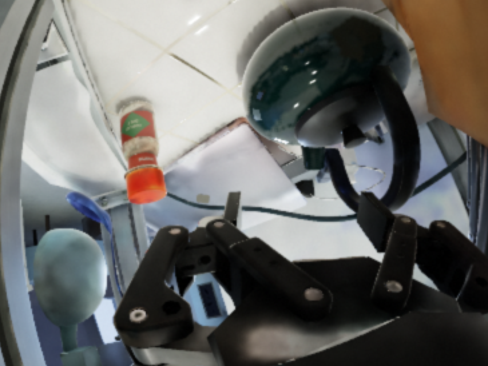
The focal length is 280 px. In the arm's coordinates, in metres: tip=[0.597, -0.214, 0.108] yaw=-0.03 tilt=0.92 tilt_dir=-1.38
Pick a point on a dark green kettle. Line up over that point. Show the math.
Dark green kettle: pixel (325, 38)
Spot straight below the gripper: (232, 16)
Gap right in the image ≈ 0.066 m
Gap up in the image ≈ 0.011 m (as if seen from straight overhead; perspective puts the point's pixel below the landing spot)
Image right, in the arm's axes = (cos(yaw), sin(yaw)) = (cos(-0.03), sin(-0.03)) = (1.000, -0.030)
Image up, in the arm's axes = (-sin(yaw), cos(yaw)) = (0.030, 1.000)
Move = gap right × image right + gap up × image up = 0.066 × (1.000, -0.030) + 0.011 × (0.030, 1.000) = (0.066, 0.009) m
Goal = tip + move = (0.597, -0.214) + (0.066, 0.009) = (0.663, -0.205) m
Distance to move = √(0.066² + 0.009²) = 0.067 m
Lined up before moving (within 0.02 m)? 0.067 ≥ 0.02, so no
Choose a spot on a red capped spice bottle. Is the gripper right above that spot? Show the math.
Red capped spice bottle: pixel (138, 139)
Spot straight below the gripper: (232, 16)
Gap right in the image ≈ -0.123 m
Gap up in the image ≈ -0.084 m
Image right, in the arm's axes = (cos(yaw), sin(yaw)) = (cos(-0.03), sin(-0.03)) = (1.000, -0.030)
Image up, in the arm's axes = (-sin(yaw), cos(yaw)) = (0.030, 1.000)
Move = gap right × image right + gap up × image up = -0.123 × (1.000, -0.030) + (-0.084) × (0.030, 1.000) = (-0.126, -0.080) m
Goal = tip + move = (0.597, -0.214) + (-0.126, -0.080) = (0.471, -0.294) m
Distance to move = √((-0.126)² + (-0.080)²) = 0.149 m
Lined up (within 0.02 m)? 0.149 ≥ 0.02, so no
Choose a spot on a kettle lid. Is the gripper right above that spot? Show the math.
Kettle lid: pixel (354, 118)
Spot straight below the gripper: (232, 16)
Gap right in the image ≈ 0.099 m
Gap up in the image ≈ -0.063 m
Image right, in the arm's axes = (cos(yaw), sin(yaw)) = (cos(-0.03), sin(-0.03)) = (1.000, -0.030)
Image up, in the arm's axes = (-sin(yaw), cos(yaw)) = (0.030, 1.000)
Move = gap right × image right + gap up × image up = 0.099 × (1.000, -0.030) + (-0.063) × (0.030, 1.000) = (0.097, -0.066) m
Goal = tip + move = (0.597, -0.214) + (0.097, -0.066) = (0.694, -0.280) m
Distance to move = √(0.097² + (-0.066)²) = 0.117 m
Lined up (within 0.02 m)? 0.117 ≥ 0.02, so no
